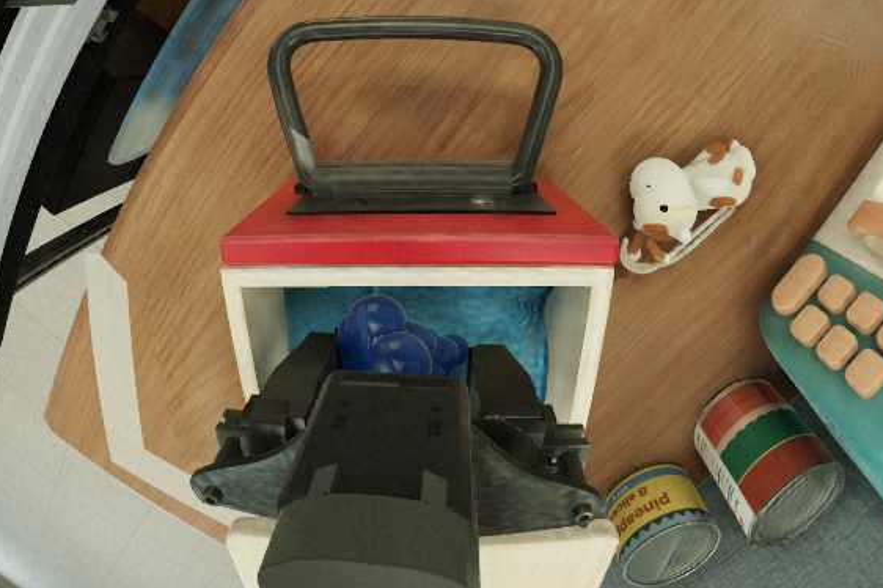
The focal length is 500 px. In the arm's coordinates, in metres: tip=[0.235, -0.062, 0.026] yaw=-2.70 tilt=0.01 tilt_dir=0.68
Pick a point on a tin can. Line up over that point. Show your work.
Tin can: at (668, 527)
Spot straight below the gripper: (406, 340)
Error right in the picture ≈ 0.141 m
Error up in the picture ≈ -0.119 m
Picture right, in the arm's axes = (cos(yaw), sin(yaw)) = (cos(-2.70), sin(-2.70)) = (-0.904, -0.427)
Picture up, in the arm's axes = (-sin(yaw), cos(yaw)) = (0.427, -0.904)
Move = error right × picture right + error up × picture up = 0.141 × (-0.904, -0.427) + (-0.119) × (0.427, -0.904) = (-0.178, 0.047) m
Goal = tip + move = (0.235, -0.062) + (-0.178, 0.047) = (0.057, -0.015) m
Distance to move = √((-0.178)² + 0.047²) = 0.184 m
Lined up to begin with (within 0.02 m)? 0.184 ≥ 0.02, so no
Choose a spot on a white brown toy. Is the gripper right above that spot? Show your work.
White brown toy: at (654, 195)
Spot straight below the gripper: (406, 340)
Error right in the picture ≈ 0.100 m
Error up in the picture ≈ 0.051 m
Picture right, in the arm's axes = (cos(yaw), sin(yaw)) = (cos(-2.70), sin(-2.70)) = (-0.904, -0.427)
Picture up, in the arm's axes = (-sin(yaw), cos(yaw)) = (0.427, -0.904)
Move = error right × picture right + error up × picture up = 0.100 × (-0.904, -0.427) + 0.051 × (0.427, -0.904) = (-0.069, -0.089) m
Goal = tip + move = (0.235, -0.062) + (-0.069, -0.089) = (0.166, -0.151) m
Distance to move = √((-0.069)² + (-0.089)²) = 0.113 m
Lined up (within 0.02 m)? 0.113 ≥ 0.02, so no
